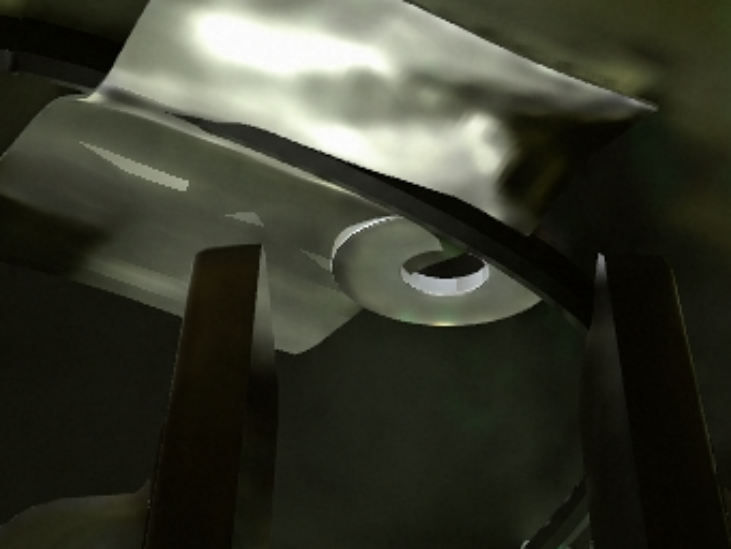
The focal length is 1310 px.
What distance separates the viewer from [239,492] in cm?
9.6

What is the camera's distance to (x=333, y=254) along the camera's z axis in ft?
0.407

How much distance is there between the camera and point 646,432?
0.099 m

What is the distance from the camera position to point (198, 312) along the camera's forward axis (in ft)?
0.361

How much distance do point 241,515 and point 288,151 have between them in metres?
0.028

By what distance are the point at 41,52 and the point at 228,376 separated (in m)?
0.028

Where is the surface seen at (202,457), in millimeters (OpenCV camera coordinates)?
(-12, 14, 98)

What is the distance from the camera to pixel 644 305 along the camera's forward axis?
0.360 ft

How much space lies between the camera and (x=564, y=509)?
0.169 metres

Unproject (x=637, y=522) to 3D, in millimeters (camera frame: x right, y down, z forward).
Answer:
(20, 18, 95)

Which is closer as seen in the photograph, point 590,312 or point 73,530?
point 73,530

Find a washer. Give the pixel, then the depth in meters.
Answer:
(440, 301), 0.131 meters

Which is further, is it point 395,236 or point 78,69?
point 395,236

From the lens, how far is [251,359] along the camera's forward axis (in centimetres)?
10.7

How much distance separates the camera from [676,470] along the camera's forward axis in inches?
3.76
